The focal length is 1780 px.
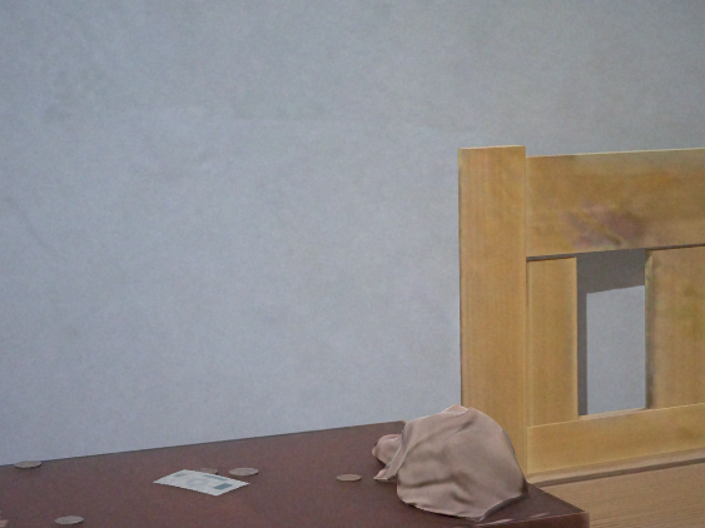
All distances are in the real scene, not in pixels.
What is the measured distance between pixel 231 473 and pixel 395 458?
13.4cm

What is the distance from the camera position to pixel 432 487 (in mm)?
1308

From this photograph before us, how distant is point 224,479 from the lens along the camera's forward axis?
138.6cm

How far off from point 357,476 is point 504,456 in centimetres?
13.4

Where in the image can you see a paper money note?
[218, 483]

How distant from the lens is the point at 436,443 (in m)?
1.320

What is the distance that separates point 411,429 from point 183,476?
186 millimetres

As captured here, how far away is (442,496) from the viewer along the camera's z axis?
1298 millimetres

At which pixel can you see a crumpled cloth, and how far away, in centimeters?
(473, 474), 130.2 centimeters

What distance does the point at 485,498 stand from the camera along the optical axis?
1.296 m

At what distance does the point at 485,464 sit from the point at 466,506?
4.0 centimetres

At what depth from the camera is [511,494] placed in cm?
131.4

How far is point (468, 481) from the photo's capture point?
4.253ft

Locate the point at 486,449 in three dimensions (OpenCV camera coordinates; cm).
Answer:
(9.9, 13.7, 131.3)

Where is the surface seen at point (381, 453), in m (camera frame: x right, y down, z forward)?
(0.023, 0.151, 1.419)

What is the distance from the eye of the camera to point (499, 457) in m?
1.316
